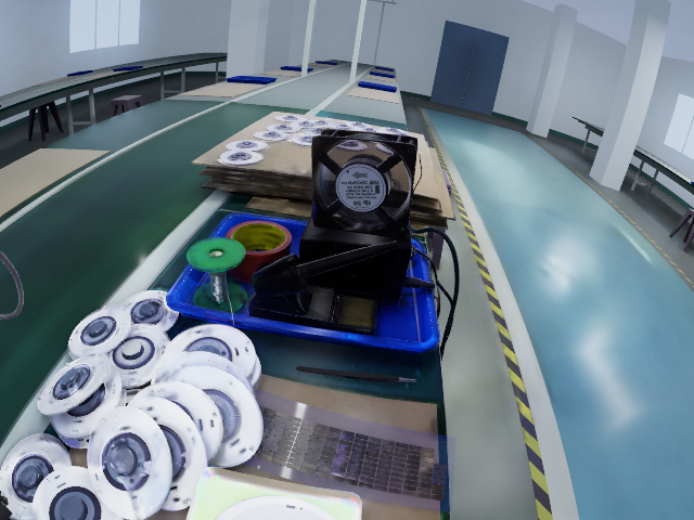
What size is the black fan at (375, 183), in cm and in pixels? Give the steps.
Physical span ≈ 12.1 cm
Endpoints: (312, 177), (415, 188)
Span in pixels = √((415 − 312)² + (188 − 177)²) = 104 px
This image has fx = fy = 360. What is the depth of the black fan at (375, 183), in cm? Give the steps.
Depth = focal length × physical span / span in pixels = 360 × 12.1 / 104 = 41.9 cm
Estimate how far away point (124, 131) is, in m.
1.037
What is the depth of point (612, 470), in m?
0.912
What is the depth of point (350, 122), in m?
1.055
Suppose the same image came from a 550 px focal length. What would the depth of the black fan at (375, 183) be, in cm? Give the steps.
Depth = focal length × physical span / span in pixels = 550 × 12.1 / 104 = 64.0 cm
